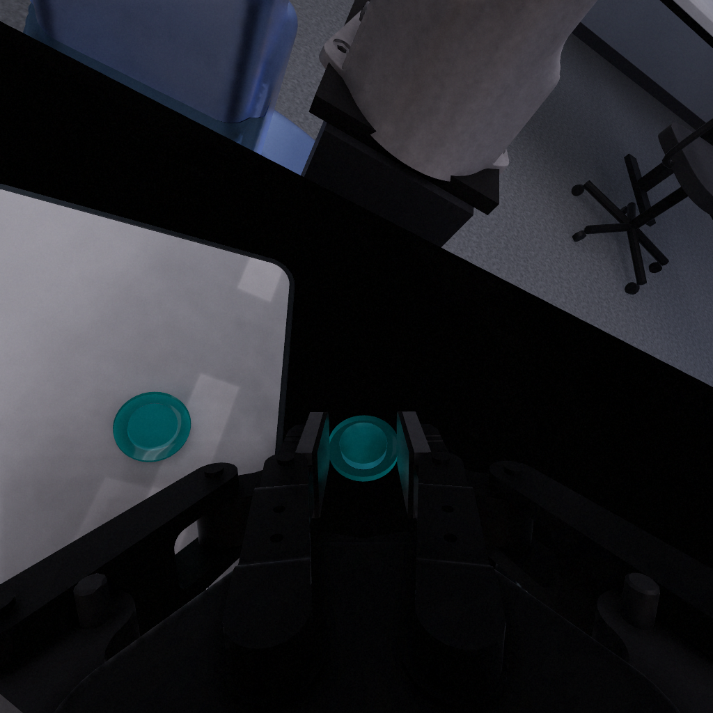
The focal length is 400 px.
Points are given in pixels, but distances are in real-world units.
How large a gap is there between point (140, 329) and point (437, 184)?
26.2 centimetres

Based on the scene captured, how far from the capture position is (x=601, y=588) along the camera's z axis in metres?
0.079

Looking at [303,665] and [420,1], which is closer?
[303,665]

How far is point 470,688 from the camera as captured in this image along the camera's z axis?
0.051 metres

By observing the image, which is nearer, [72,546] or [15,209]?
[72,546]

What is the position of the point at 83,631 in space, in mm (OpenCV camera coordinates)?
(-47, 48, 70)

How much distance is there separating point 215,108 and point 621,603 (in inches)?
20.43

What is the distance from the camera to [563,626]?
0.063m

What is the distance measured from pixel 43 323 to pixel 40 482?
0.064 metres

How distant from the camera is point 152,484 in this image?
0.531 feet

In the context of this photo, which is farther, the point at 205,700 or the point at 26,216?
the point at 26,216

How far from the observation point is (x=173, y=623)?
6.4 cm

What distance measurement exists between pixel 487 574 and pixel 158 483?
5.63 inches

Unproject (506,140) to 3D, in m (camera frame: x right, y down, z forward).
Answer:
(0.124, -0.178, 0.334)

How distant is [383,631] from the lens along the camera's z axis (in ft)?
0.203

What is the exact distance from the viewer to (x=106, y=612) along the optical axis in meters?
0.072

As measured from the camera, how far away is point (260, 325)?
21.0 centimetres
